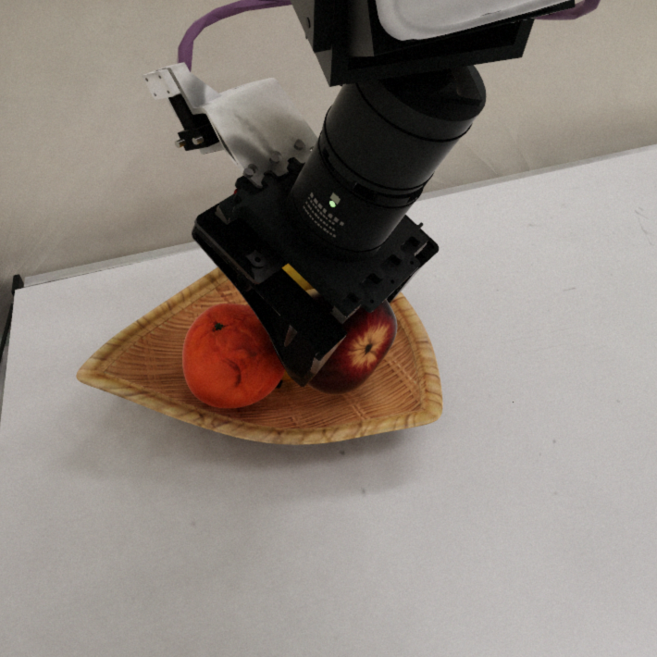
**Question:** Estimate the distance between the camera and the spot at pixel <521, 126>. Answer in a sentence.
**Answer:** It's roughly 693 mm from the lens.

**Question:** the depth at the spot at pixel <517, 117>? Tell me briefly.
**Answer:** Roughly 685 mm.

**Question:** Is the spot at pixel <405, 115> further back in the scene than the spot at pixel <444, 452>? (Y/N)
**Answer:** N

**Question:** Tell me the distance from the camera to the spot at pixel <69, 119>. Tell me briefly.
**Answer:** Approximately 565 mm.

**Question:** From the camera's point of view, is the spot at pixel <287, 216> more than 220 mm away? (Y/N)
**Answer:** Y

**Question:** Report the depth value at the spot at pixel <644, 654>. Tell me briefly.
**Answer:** About 335 mm.

